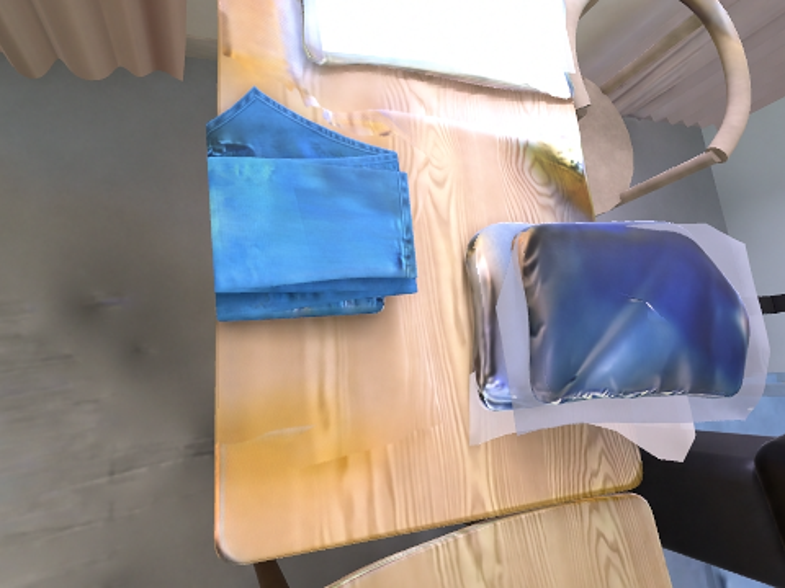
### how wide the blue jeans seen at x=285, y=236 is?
About 0.237 m

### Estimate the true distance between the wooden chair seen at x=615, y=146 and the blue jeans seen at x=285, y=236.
About 1.097 m

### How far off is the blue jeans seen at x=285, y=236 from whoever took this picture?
About 0.495 m

